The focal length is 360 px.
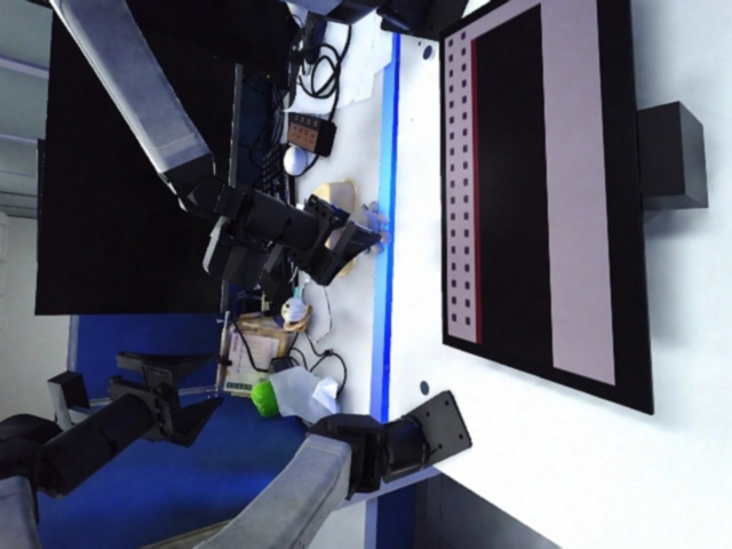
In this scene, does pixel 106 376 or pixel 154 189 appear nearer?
pixel 154 189

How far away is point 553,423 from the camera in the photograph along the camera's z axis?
338 millimetres

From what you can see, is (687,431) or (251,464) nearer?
(687,431)

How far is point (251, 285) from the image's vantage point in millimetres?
462

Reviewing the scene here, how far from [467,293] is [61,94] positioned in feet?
2.882

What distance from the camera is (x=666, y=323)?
269mm

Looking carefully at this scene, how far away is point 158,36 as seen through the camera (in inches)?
32.18

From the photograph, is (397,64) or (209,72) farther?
(397,64)

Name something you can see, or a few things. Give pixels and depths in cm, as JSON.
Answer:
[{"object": "black cable", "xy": [337, 85], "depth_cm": 73.0}, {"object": "black brown box", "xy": [303, 135], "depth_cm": 79.5}, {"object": "white paper sheet", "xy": [378, 54], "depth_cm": 63.0}]

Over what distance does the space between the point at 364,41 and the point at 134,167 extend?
0.552 m

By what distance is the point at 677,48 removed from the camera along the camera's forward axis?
27.1cm

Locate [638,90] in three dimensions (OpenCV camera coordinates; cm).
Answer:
(22.1, -14.9, 29.2)

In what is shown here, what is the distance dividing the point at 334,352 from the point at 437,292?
1.001 ft

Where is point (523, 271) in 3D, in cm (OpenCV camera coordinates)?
(13.2, -0.2, 30.2)

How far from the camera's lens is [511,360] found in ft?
1.004

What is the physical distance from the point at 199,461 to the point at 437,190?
60.4 centimetres

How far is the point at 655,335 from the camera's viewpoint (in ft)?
0.898

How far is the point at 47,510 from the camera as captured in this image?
0.484 meters
